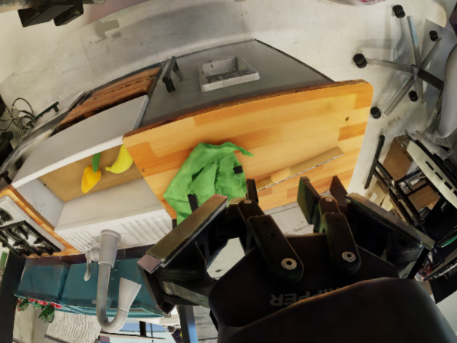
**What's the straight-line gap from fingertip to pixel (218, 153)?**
14.9 centimeters.

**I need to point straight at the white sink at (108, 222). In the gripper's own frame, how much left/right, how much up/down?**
29.8 centimeters to the left, then 15.5 centimeters down.

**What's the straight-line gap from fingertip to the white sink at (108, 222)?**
36.5 centimeters.

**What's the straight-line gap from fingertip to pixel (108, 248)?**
38.1 centimeters.

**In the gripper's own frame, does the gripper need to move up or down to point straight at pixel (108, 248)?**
Down.

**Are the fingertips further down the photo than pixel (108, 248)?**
No.

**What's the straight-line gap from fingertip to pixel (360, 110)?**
24.6 centimeters.

